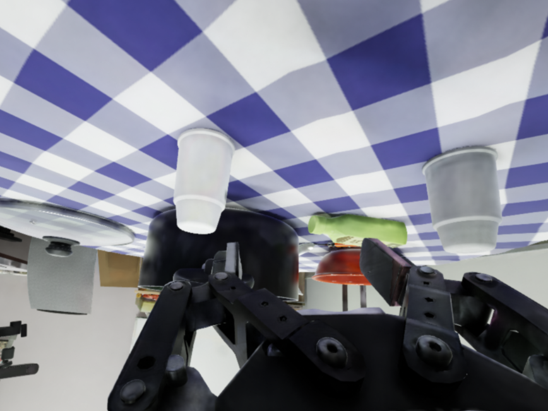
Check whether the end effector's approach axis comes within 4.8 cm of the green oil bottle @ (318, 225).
no

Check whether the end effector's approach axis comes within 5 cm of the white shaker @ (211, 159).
no

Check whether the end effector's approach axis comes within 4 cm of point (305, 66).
no

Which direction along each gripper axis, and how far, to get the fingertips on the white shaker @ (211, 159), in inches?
2.2 in left / 1.9 in up / 1.8 in forward

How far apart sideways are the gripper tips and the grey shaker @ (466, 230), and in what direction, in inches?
4.7 in right

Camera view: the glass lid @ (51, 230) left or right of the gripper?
left

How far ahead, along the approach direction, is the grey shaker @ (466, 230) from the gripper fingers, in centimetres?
approx. 2.0 cm

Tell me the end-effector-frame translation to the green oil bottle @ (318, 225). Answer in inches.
2.4 in right / 1.8 in down / 6.3 in forward

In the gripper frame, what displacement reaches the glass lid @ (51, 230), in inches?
13.6 in left / 3.7 in down / 10.3 in forward

